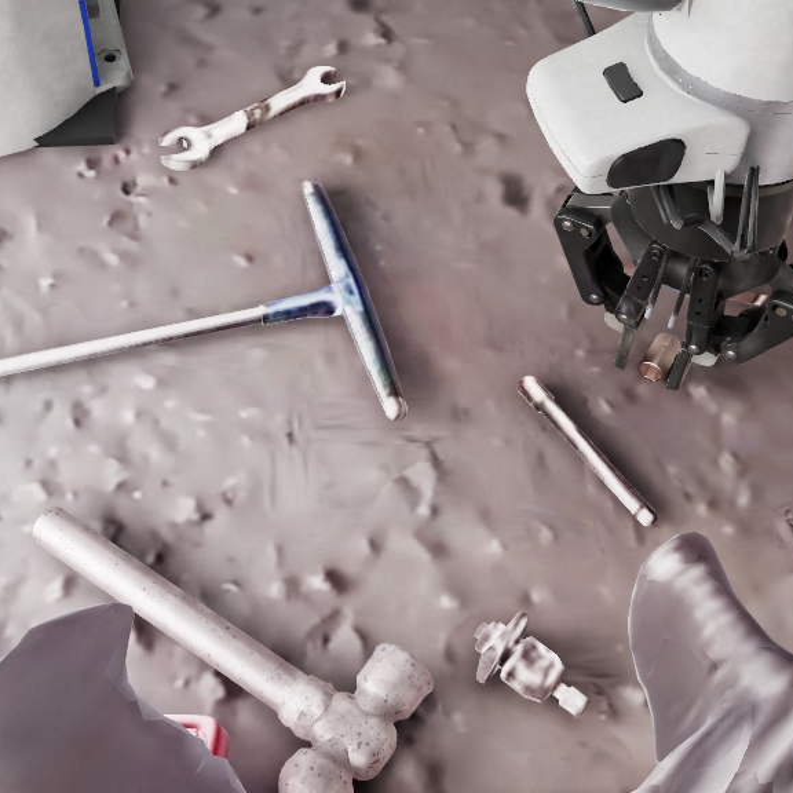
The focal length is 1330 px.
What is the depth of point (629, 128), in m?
0.529
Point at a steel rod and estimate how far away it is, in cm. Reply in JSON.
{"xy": [625, 492], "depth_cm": 67.5}
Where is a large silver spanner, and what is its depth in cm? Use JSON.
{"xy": [242, 123], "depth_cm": 83.5}
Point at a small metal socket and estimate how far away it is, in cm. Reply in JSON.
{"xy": [657, 366], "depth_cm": 71.5}
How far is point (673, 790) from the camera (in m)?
0.278
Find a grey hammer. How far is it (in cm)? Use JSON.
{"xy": [387, 697], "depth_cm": 59.0}
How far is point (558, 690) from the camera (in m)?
0.605
